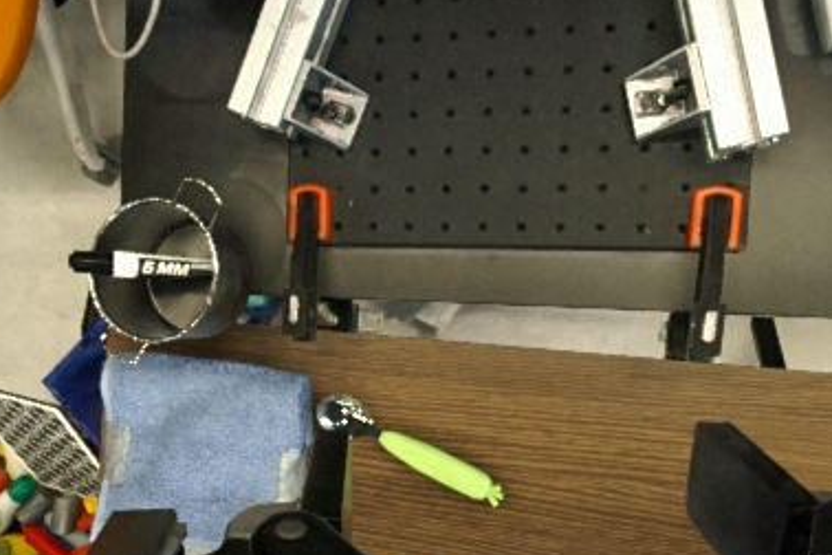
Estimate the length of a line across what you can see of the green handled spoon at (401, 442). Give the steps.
Actual size ≈ 14.8 cm
Endpoints: (319, 403), (499, 489)
Apparent size = √((499 − 319)² + (489 − 403)²) = 199 px
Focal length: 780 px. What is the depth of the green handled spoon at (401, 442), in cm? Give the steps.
Distance from the camera = focal length × actual size / apparent size = 780 × 14.8 / 199 = 58.0 cm
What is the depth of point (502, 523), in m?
0.574
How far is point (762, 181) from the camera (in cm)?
49.6
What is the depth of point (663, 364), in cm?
54.5
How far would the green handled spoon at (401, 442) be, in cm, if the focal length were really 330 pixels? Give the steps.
Distance from the camera = focal length × actual size / apparent size = 330 × 14.8 / 199 = 24.5 cm
